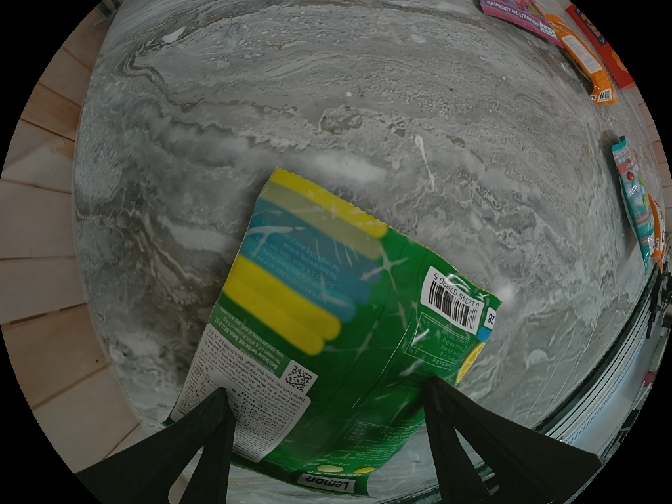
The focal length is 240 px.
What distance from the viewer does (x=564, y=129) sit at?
0.114 m

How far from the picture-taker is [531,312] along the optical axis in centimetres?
11.3

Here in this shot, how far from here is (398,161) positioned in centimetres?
10.6

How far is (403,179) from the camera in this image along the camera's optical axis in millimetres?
106

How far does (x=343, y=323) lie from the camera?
8.0cm

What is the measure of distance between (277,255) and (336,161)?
52 mm

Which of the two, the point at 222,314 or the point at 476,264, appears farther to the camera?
the point at 476,264

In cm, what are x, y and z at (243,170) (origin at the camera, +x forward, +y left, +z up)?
(10.1, 4.4, 3.9)

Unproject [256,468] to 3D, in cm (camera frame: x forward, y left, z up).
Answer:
(8.3, 4.2, -11.4)

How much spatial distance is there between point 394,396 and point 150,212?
0.147m

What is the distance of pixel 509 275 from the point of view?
0.111m

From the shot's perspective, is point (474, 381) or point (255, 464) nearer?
point (255, 464)

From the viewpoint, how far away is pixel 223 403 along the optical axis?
75 mm

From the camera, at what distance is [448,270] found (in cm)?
9.1

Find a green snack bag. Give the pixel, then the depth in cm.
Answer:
[388, 319], 8.0 cm

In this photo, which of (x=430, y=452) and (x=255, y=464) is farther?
(x=430, y=452)

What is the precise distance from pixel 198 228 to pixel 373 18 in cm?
17.2

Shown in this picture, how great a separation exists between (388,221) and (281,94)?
8.5 centimetres
